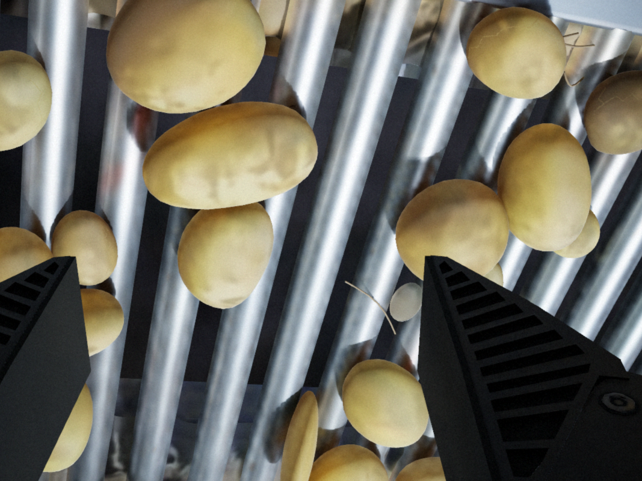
Prompt: Which is closer to the camera if you compare the surface at (574,268) and the round potato at pixel (523,58)?
Response: The round potato at pixel (523,58).

Prompt: Which is closer to the camera if you compare the surface at (183,195) and the surface at (268,281)?
Response: The surface at (183,195).

Prompt: Which is closer to the camera if you compare the surface at (473,384) and the surface at (414,306)?
Response: The surface at (473,384).

Prompt: Which is closer to the camera if you compare the surface at (605,175) and the surface at (284,160)?
Response: The surface at (284,160).

Prompt: Estimate the true distance between the surface at (268,281) and the large yellow potato at pixel (536,213). Use inches.
Response: 5 in.

